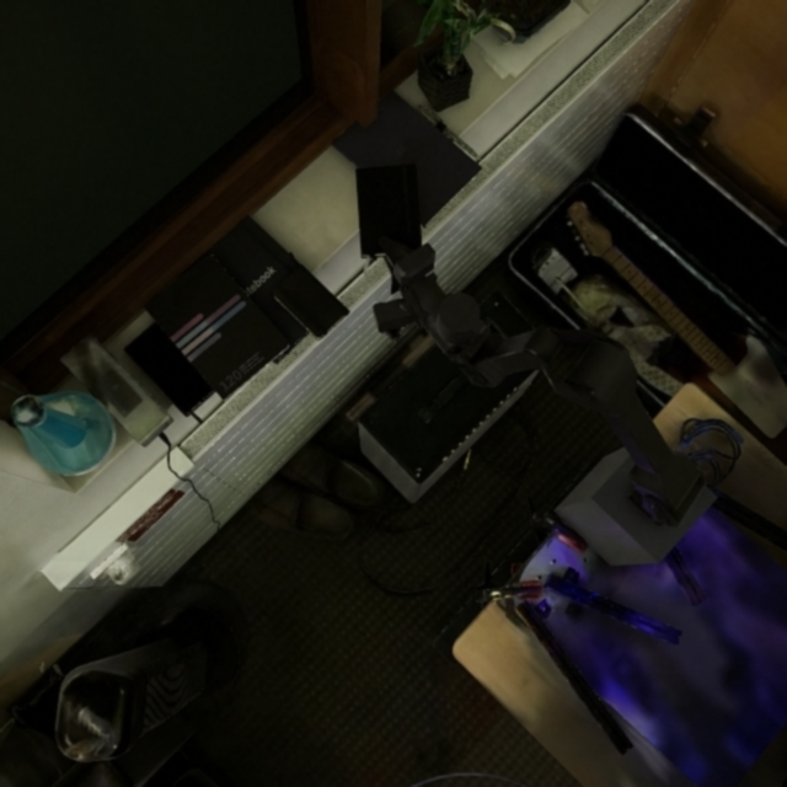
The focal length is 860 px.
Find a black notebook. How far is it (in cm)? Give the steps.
Pixel: (199, 301)
Edges: (177, 279), (258, 373)
Size in the image = √((258 − 177)² + (373 − 279)²) = 124 px
Real size ≈ 19.6 cm
Depth = focal length × real size ÷ size in the image = 860 × 19.6 ÷ 124 = 135.9 cm
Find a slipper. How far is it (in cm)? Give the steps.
Pixel: (305, 499)
Edges: (297, 522), (315, 490)
Size in the image = √((315 − 297)² + (522 − 490)²) = 37 px
Real size ≈ 9.7 cm
Depth = focal length × real size ÷ size in the image = 860 × 9.7 ÷ 37 = 225.5 cm
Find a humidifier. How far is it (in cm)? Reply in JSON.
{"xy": [67, 418], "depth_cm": 114.5}
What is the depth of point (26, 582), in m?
1.433
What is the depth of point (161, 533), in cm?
170.3
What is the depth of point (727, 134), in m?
2.140
